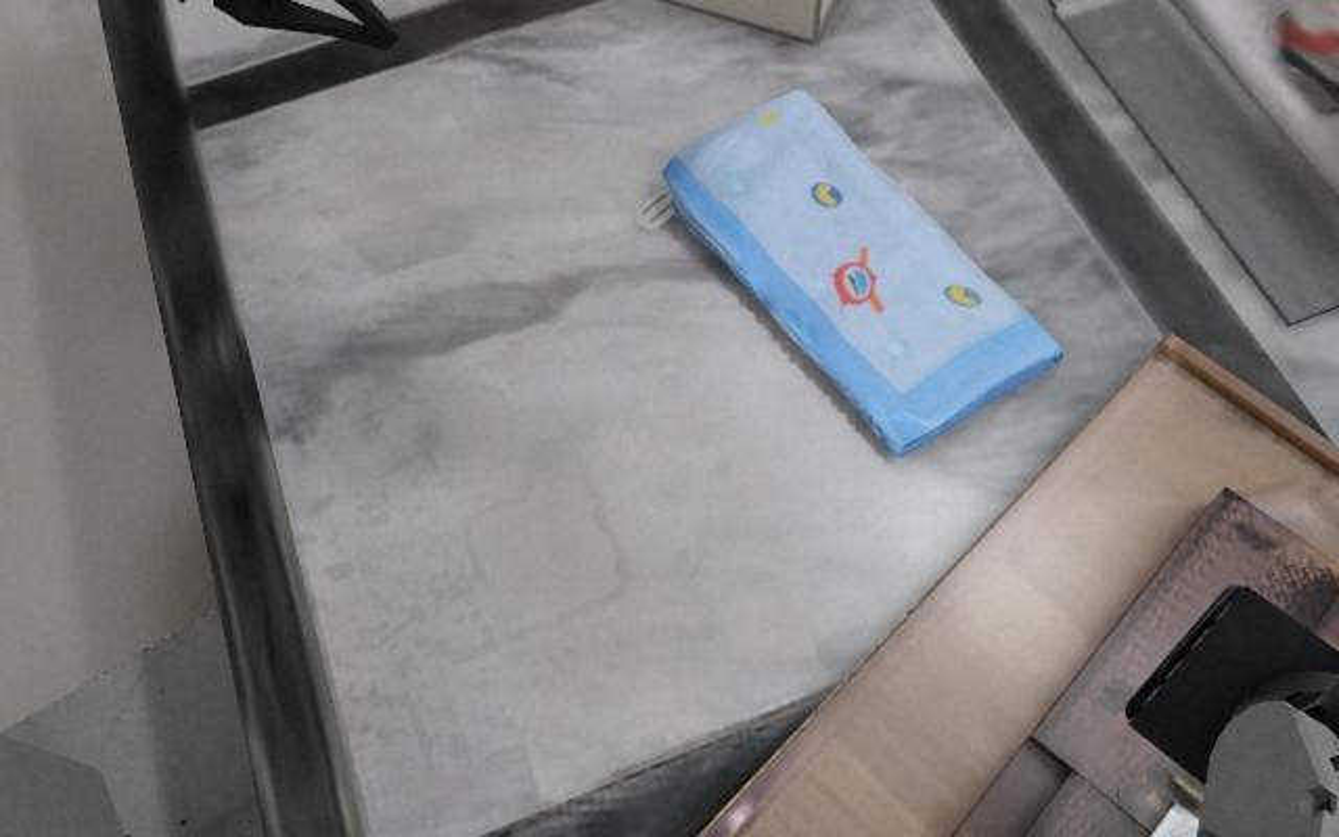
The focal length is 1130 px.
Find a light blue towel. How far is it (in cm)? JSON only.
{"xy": [800, 193], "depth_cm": 74.3}
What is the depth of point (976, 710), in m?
0.602
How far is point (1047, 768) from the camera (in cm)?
57.0
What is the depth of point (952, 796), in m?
0.584
